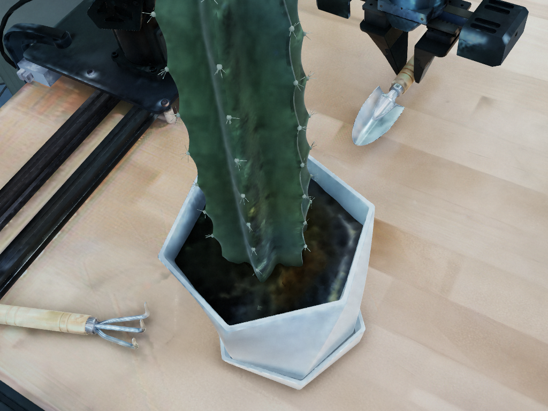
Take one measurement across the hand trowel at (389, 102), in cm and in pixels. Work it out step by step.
Real span ≈ 3.5 cm
Edges: (373, 90), (401, 112)
Apparent span = √((401 - 373)² + (112 - 90)²) = 36 px
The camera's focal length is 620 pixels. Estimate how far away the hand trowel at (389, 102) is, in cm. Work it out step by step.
Distance = focal length × real span / apparent span = 620 × 3.5 / 36 = 60.3 cm
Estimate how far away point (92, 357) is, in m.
0.527
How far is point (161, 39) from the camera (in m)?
0.642
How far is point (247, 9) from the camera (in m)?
0.244
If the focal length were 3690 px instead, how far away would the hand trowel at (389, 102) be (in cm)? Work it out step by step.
Distance = focal length × real span / apparent span = 3690 × 3.5 / 36 = 358.8 cm
